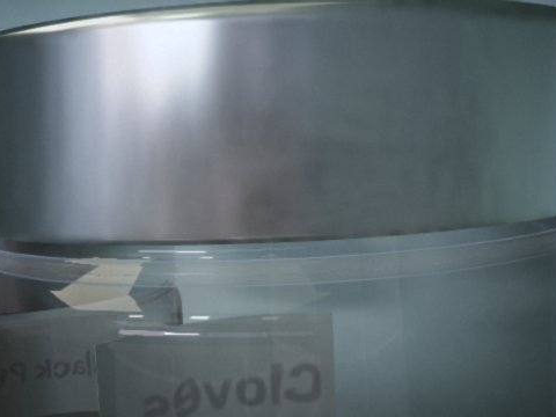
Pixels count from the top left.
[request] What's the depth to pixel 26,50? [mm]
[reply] Looks like 59 millimetres.
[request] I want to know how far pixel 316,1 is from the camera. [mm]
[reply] Estimated at 53 millimetres.
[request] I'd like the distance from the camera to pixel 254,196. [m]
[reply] Somewhere near 0.054 metres.
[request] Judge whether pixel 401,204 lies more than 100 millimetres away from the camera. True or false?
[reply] false
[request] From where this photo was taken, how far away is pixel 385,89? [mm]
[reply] Close to 54 millimetres.
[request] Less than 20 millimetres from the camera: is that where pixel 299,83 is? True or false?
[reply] false
